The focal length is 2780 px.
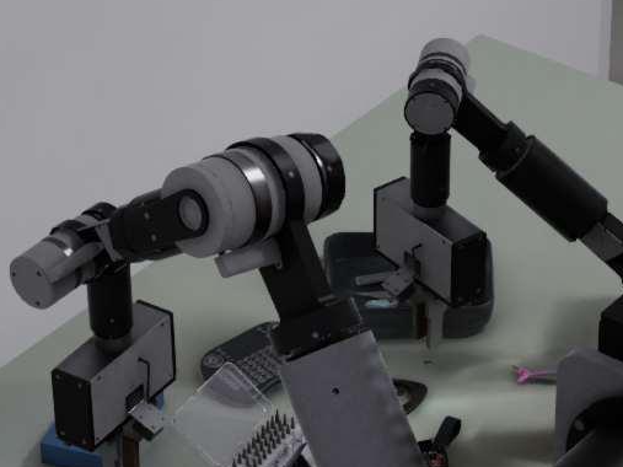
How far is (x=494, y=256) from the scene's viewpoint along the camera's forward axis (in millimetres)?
3303

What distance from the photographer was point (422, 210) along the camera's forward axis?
2993mm

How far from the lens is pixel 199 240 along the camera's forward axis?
228.2 centimetres

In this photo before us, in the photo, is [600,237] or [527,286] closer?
[600,237]

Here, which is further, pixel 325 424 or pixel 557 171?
pixel 557 171

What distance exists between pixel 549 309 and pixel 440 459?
0.32 meters

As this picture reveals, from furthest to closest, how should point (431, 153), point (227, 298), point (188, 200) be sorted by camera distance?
point (227, 298)
point (431, 153)
point (188, 200)

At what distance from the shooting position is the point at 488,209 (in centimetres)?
338.6

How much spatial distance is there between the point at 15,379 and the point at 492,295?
54.8 centimetres

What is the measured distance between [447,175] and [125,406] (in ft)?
1.54

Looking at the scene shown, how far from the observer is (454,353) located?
3.15 metres

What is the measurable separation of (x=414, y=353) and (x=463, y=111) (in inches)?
12.59

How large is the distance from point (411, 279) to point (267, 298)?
0.27 metres

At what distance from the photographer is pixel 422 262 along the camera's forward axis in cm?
302.0

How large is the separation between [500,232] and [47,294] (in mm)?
913

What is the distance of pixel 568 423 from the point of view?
2442 mm

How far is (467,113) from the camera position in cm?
297.7

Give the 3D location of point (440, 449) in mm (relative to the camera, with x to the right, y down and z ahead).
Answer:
(138, 230, 2976)

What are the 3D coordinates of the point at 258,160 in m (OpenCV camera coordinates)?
(-0.044, -0.060, 2.296)

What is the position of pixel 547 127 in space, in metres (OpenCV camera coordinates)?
(0.300, -0.135, 3.539)

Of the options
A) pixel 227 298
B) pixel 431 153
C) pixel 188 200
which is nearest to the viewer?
pixel 188 200

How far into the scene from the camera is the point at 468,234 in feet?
9.76

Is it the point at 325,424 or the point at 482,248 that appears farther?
the point at 482,248
